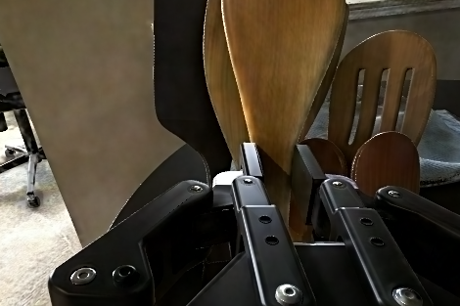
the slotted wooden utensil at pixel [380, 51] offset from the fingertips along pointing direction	5.7 cm.
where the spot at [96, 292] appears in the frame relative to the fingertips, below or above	Below.
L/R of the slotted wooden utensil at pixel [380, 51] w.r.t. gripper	Right.
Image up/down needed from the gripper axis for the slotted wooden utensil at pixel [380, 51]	Up.
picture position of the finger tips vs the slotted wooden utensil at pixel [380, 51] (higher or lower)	Lower.
